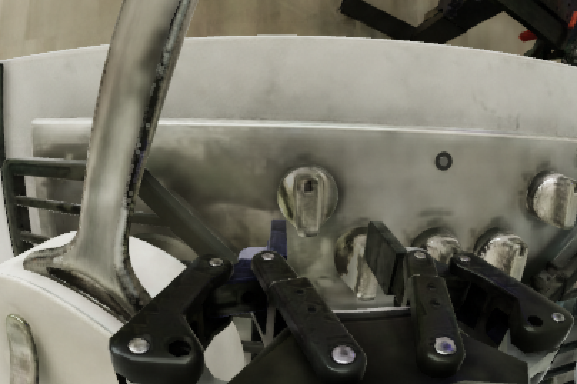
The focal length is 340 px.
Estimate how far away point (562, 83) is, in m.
0.222
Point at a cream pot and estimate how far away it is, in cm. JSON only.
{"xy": [77, 263], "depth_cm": 13.0}
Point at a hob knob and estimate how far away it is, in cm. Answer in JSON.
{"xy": [299, 201], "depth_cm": 21.2}
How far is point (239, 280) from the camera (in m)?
0.113
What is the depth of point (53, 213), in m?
0.292
